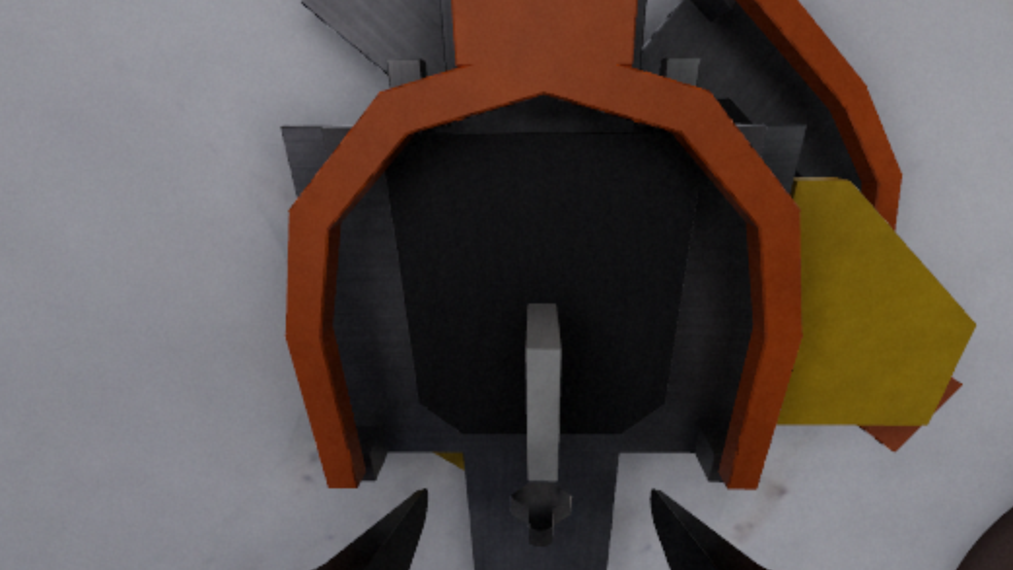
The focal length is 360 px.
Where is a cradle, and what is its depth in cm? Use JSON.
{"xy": [578, 288], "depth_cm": 6.1}
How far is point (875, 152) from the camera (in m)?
0.077
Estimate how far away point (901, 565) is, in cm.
12.8
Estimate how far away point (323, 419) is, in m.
0.064
